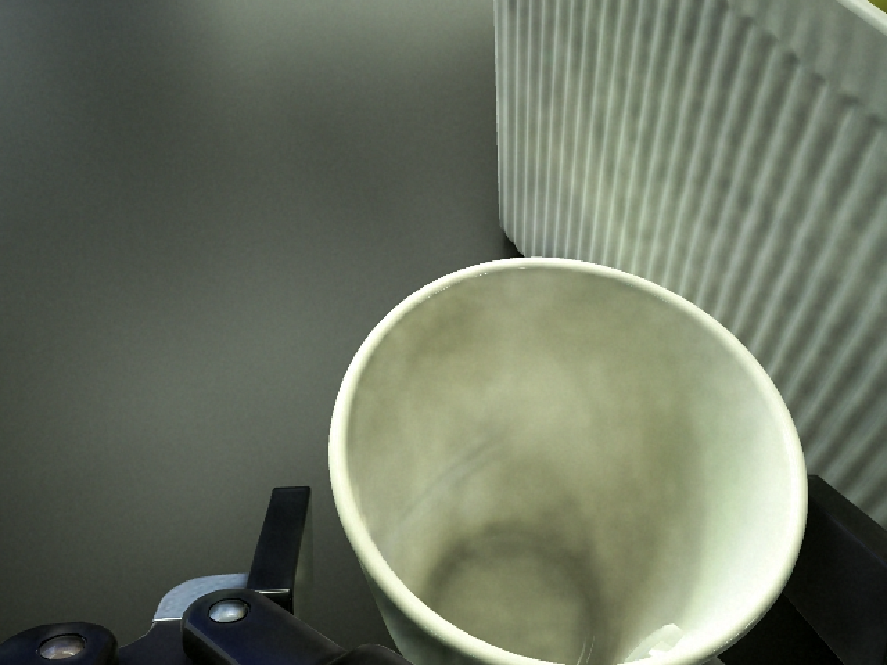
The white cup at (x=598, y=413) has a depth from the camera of 20.0cm.
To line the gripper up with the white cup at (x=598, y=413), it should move 2.0cm to the right and 0.6cm up.
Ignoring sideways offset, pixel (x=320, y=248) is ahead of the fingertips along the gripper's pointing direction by 16.3cm.
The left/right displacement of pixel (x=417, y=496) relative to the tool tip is 2.2cm to the left.
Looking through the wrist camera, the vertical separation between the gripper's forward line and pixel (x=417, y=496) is 1.7cm down.
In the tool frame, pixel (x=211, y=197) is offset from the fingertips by 9.6cm to the left, 4.2cm up and 18.6cm forward.
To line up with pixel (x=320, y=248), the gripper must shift left.
